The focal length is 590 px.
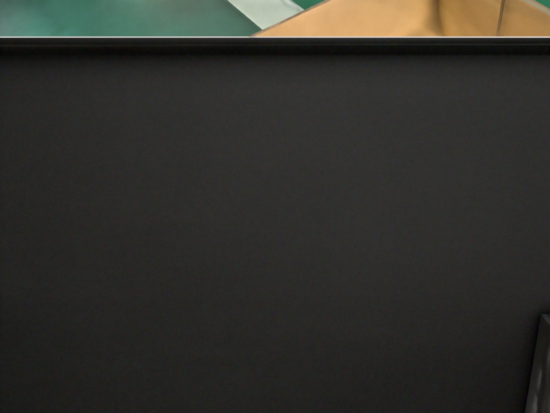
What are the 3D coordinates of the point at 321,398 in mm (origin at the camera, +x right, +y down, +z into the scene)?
(5, 22, 67)

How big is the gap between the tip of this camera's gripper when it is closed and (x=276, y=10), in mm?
416

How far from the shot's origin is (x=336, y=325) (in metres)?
0.063

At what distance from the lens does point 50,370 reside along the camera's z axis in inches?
2.57

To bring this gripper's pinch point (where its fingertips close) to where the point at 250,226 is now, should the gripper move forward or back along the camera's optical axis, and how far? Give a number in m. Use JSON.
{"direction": "back", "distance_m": 0.017}

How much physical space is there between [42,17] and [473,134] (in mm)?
536

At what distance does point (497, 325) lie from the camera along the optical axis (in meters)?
0.063

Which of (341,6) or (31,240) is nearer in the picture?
(31,240)

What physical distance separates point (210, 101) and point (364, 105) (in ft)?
0.047

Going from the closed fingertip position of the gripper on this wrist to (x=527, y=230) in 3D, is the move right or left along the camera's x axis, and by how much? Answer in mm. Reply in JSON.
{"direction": "right", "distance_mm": 28}

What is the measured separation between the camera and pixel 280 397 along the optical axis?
6.7 centimetres

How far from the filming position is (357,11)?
35.1 cm

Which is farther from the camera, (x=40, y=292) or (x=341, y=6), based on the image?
(x=341, y=6)

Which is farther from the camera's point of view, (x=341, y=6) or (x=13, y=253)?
(x=341, y=6)

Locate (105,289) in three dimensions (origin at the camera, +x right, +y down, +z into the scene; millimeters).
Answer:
(-18, 9, 62)

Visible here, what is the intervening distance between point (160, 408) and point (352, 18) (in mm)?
321

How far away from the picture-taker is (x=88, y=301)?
0.062 meters

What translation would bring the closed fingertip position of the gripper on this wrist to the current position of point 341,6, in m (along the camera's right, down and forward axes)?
(0.042, -0.135, 0.269)

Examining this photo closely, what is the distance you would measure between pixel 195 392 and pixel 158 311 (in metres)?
0.011

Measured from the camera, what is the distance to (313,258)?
60 millimetres

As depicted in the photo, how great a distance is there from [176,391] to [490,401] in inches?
1.39

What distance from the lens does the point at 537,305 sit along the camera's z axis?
0.062 metres

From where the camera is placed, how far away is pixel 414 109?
5.5 centimetres

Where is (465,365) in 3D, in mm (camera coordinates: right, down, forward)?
(21, 17, 65)
